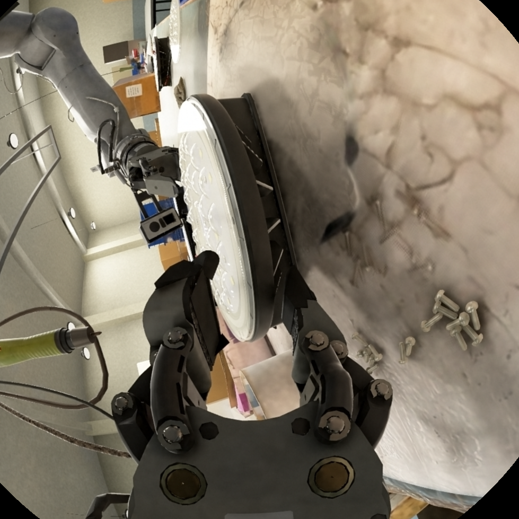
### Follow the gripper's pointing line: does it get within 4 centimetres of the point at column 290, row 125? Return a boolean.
False

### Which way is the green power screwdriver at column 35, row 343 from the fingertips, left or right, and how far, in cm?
Left by 28.4 centimetres

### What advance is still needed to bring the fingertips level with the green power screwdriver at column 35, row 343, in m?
0.005 metres

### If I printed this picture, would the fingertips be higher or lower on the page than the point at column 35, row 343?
Higher

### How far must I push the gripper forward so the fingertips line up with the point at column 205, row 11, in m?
0.240 metres

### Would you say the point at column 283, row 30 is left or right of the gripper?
Right

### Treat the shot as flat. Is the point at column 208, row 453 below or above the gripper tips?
Below

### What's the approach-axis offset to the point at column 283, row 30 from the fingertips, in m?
0.046 metres

